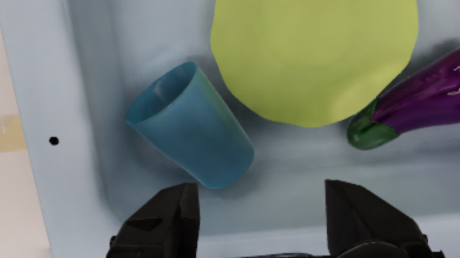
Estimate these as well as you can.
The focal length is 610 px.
**Question:** What does the blue cup measure lengthwise in centimetres? Digits only.
**Answer:** 5.5

**Question:** need width of the blue cup
Answer in centimetres. Digits only.
**Answer:** 3.3

